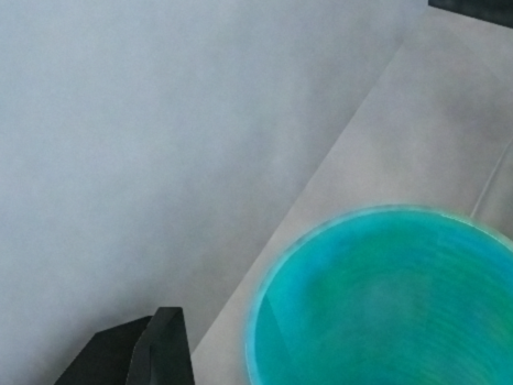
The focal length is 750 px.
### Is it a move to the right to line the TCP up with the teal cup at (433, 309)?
Yep

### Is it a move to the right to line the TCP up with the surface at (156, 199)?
Nope

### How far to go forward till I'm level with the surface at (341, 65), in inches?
3.0 inches

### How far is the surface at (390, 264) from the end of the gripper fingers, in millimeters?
14 millimeters

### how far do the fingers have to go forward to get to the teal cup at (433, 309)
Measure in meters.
0.008 meters

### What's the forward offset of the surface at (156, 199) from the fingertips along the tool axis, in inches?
0.6 inches

